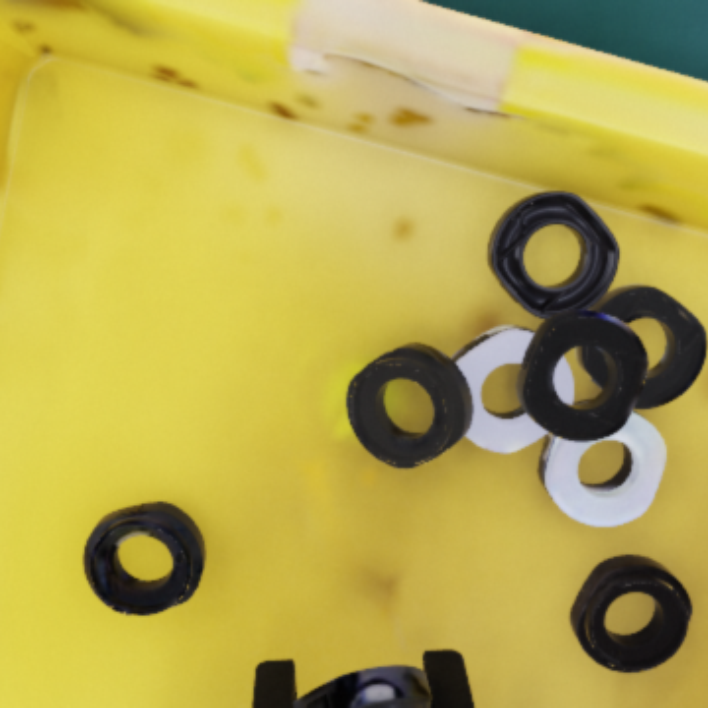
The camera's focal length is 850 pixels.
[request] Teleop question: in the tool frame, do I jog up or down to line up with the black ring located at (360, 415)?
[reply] It's up.
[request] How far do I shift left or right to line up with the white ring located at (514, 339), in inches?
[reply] Estimate: 1.3 in to the right.
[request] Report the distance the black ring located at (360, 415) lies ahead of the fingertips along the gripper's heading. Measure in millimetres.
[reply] The black ring located at (360, 415): 30 mm.
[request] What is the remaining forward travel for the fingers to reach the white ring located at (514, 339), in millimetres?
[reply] 29 mm or so.
